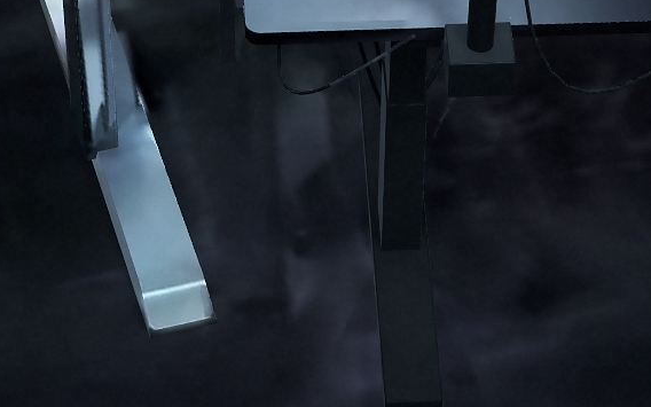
Operator: Depth-wise, which is further back, pixel (461, 32) or pixel (376, 126)? Reply in plain English.
Robot: Out of pixel (461, 32) and pixel (376, 126), the one further from the camera is pixel (376, 126).
Operator: Length of the straight line joining pixel (393, 192) and pixel (422, 216), in m? Reply in plain English.
Robot: Going straight from pixel (393, 192) to pixel (422, 216) covers 0.13 m.
Operator: How far do you reckon pixel (415, 250) is from pixel (383, 75), in m? Reply in plain English.
Robot: The distance of pixel (415, 250) from pixel (383, 75) is about 0.28 m.
Operator: is pixel (415, 250) closer than 9 m to the camera
Robot: yes
